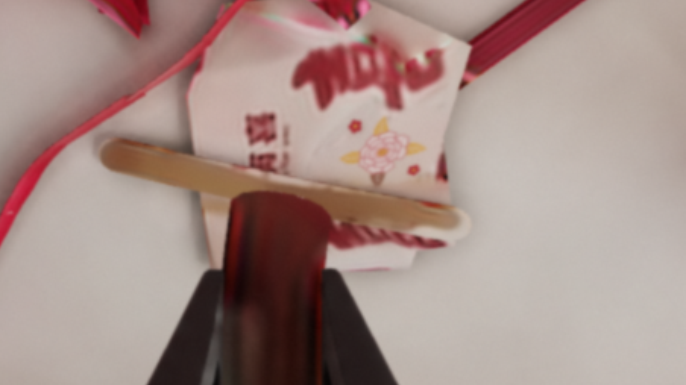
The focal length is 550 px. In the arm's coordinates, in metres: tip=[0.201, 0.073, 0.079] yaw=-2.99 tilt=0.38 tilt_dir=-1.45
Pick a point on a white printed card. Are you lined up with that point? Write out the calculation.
White printed card: pixel (278, 81)
Spot straight below the gripper: (267, 121)
Offset right in the picture ≈ 0.005 m
Offset up in the picture ≈ 0.017 m
Picture right, in the arm's axes = (cos(yaw), sin(yaw)) = (cos(-2.99), sin(-2.99)) = (-0.989, -0.151)
Picture up, in the arm's axes = (-sin(yaw), cos(yaw)) = (0.151, -0.989)
Move = offset right × picture right + offset up × picture up = 0.005 × (-0.989, -0.151) + 0.017 × (0.151, -0.989) = (-0.002, -0.018) m
Goal = tip + move = (0.201, 0.073) + (-0.002, -0.018) = (0.199, 0.055) m
Distance to move = √((-0.002)² + (-0.018)²) = 0.018 m
Lined up (within 0.02 m)? 0.018 < 0.02, so yes
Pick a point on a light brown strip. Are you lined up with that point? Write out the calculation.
Light brown strip: pixel (421, 223)
Spot straight below the gripper: (267, 121)
Offset right in the picture ≈ 0.061 m
Offset up in the picture ≈ -0.039 m
Picture right, in the arm's axes = (cos(yaw), sin(yaw)) = (cos(-2.99), sin(-2.99)) = (-0.989, -0.151)
Picture up, in the arm's axes = (-sin(yaw), cos(yaw)) = (0.151, -0.989)
Move = offset right × picture right + offset up × picture up = 0.061 × (-0.989, -0.151) + (-0.039) × (0.151, -0.989) = (-0.066, 0.029) m
Goal = tip + move = (0.201, 0.073) + (-0.066, 0.029) = (0.135, 0.102) m
Distance to move = √((-0.066)² + 0.029²) = 0.072 m
Lined up (within 0.02 m)? 0.072 ≥ 0.02, so no
